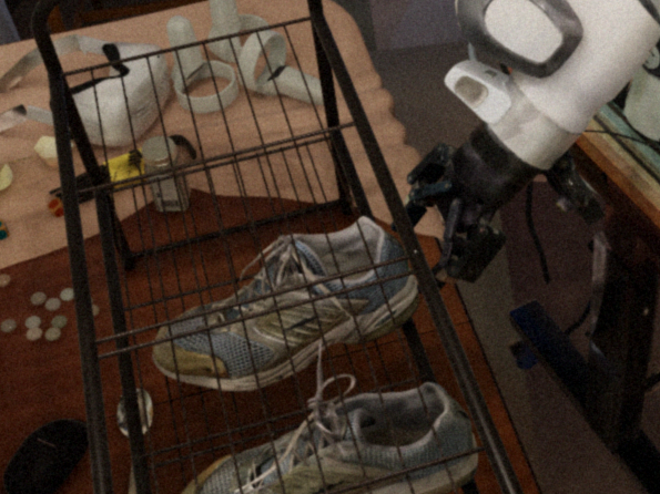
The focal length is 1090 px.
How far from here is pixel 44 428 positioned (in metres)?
1.227

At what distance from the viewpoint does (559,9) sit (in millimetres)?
905

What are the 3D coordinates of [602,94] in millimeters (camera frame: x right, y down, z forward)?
(242, -136, 947)

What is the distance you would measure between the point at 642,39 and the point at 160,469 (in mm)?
681

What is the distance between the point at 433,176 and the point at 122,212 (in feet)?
1.738

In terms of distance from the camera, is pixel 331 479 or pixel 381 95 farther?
pixel 381 95

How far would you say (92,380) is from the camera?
0.892m

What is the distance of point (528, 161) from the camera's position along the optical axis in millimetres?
980

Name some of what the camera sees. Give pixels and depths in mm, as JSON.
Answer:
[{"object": "vr headset", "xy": [33, 61], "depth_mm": 1620}]

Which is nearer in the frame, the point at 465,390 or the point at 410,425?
the point at 465,390

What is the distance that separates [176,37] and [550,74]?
759 millimetres

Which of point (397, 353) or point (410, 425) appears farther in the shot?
point (397, 353)

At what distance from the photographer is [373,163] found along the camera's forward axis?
1025 millimetres

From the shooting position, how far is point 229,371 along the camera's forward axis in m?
1.062

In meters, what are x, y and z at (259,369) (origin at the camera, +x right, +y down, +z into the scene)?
(-0.068, 0.119, 1.064)

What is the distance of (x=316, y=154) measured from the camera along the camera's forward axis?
151.8 centimetres

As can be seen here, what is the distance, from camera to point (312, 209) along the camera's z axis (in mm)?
1419

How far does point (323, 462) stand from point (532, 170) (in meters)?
0.329
